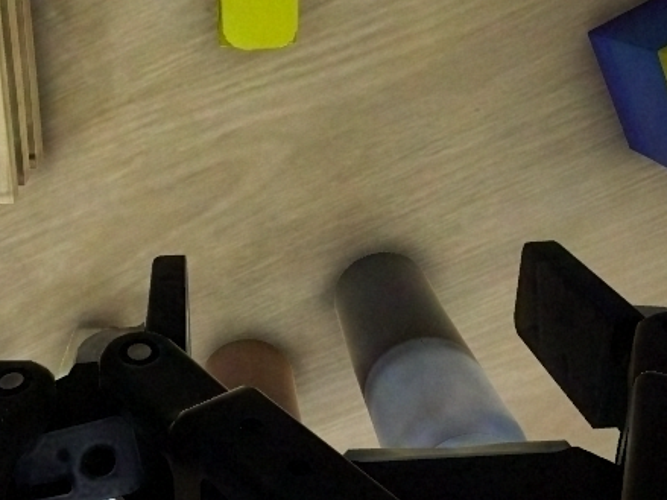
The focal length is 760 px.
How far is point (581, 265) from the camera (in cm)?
14.6
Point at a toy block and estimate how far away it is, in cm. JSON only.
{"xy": [617, 94], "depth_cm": 34.6}
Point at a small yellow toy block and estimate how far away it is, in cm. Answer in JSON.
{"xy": [254, 23], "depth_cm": 28.3}
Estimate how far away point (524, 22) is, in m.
0.342
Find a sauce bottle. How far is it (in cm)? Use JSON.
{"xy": [441, 389], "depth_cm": 26.4}
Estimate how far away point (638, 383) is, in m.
0.098
